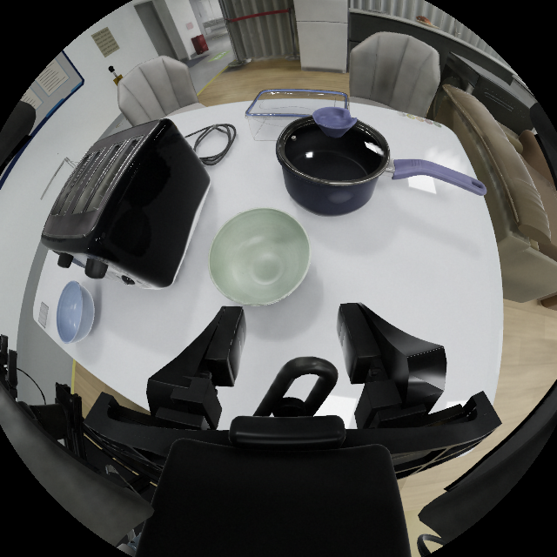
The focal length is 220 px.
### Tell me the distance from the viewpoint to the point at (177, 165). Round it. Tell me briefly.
The point at (177, 165) sits about 0.27m away.

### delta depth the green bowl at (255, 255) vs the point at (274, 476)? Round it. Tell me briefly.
0.29m, approximately.

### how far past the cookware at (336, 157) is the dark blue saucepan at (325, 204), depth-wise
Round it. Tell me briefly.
Roughly 0.05m farther from the camera.

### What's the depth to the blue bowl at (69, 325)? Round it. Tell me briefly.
0.32m.

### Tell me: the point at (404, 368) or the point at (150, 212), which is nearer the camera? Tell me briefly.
The nearer one is the point at (404, 368).

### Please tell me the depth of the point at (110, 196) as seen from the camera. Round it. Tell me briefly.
The camera is 0.18m from the point at (110, 196).

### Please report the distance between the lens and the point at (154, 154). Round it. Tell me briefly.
It's about 0.22m away.

